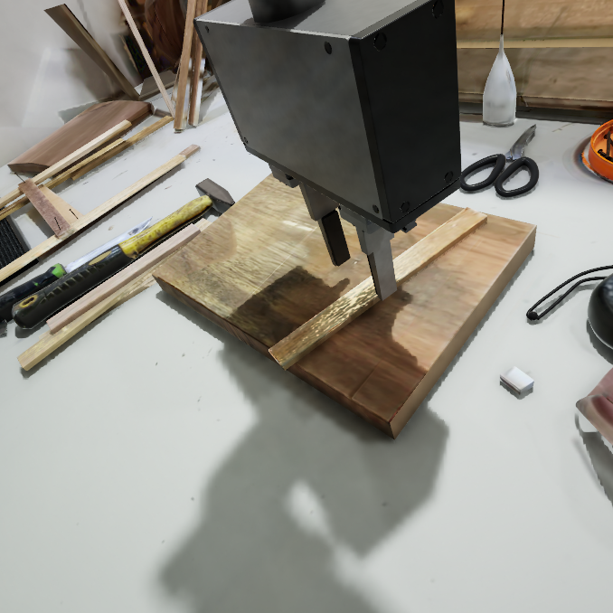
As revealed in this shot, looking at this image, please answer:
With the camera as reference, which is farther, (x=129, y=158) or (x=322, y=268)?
(x=129, y=158)

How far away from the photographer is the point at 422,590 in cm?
22.2

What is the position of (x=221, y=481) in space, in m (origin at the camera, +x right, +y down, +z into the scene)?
(-0.055, 0.114, 0.290)

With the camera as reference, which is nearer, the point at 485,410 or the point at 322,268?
the point at 485,410

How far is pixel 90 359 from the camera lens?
0.406 meters

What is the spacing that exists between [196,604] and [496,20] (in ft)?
2.029

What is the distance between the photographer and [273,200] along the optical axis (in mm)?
458

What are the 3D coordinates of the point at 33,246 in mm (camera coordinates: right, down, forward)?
(-371, -82, 593)

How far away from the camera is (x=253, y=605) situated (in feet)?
0.781

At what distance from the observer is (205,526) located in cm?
27.3

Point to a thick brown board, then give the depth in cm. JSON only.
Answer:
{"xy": [379, 360], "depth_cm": 29.1}

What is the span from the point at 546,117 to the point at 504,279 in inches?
10.07

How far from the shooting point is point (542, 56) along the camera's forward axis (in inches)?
18.10

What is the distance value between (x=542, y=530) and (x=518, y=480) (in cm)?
2.5

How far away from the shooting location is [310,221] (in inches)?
16.37

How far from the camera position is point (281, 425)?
1.004 ft

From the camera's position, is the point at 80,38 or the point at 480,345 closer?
the point at 480,345

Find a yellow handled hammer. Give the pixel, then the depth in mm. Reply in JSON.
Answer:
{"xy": [24, 309], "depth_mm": 448}

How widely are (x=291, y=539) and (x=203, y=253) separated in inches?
10.60
